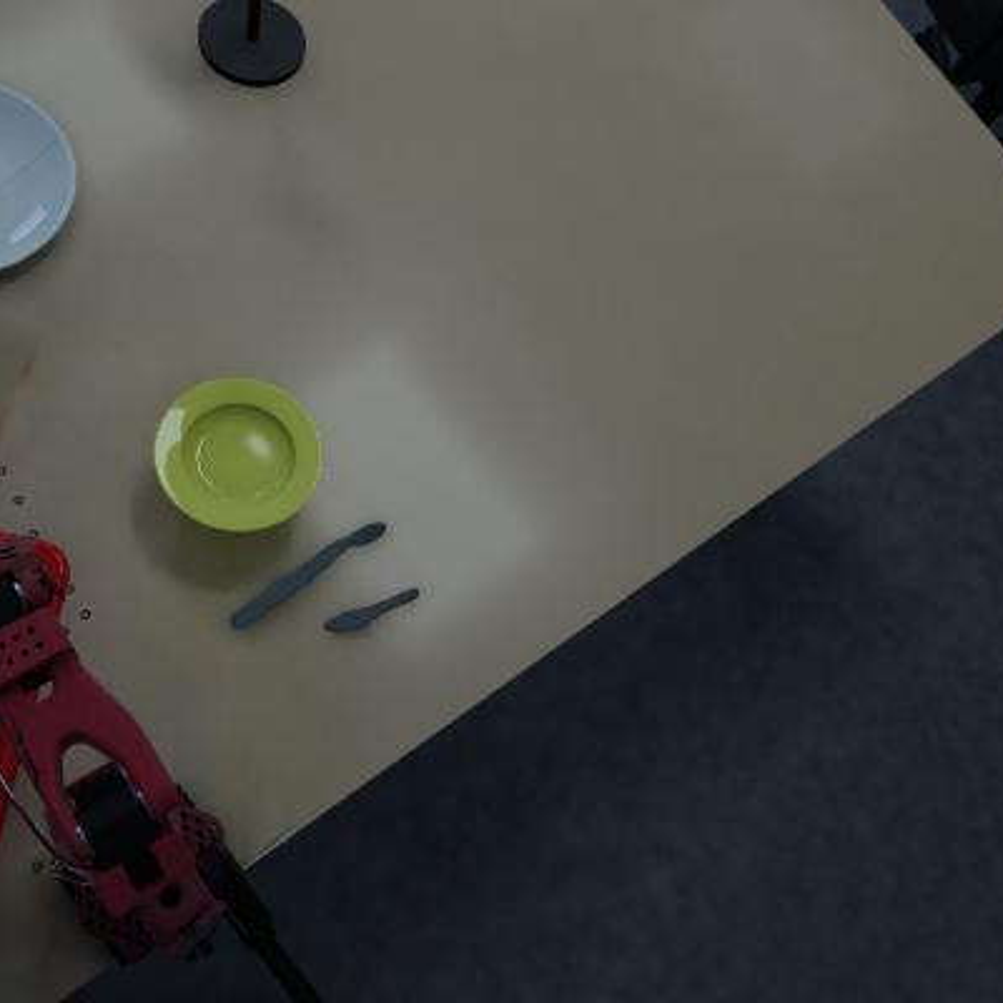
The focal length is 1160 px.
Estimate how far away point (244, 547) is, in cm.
93.6
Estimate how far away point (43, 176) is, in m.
0.993
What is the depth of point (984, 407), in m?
2.139
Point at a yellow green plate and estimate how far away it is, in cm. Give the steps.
Pixel: (224, 435)
Endpoints: (153, 455), (323, 455)
Span in pixels = 323 − 153 = 170 px
Actual span ≈ 12.8 cm
Distance from the camera = focal length × actual span / span in pixels = 1160 × 12.8 / 170 = 87.3 cm
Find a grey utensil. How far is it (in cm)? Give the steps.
Pixel: (374, 532)
Endpoints: (231, 624), (382, 521)
Span in pixels = √((382 − 231)² + (624 − 521)²) = 183 px
Actual span ≈ 14.7 cm
Distance from the camera = focal length × actual span / span in pixels = 1160 × 14.7 / 183 = 93.2 cm
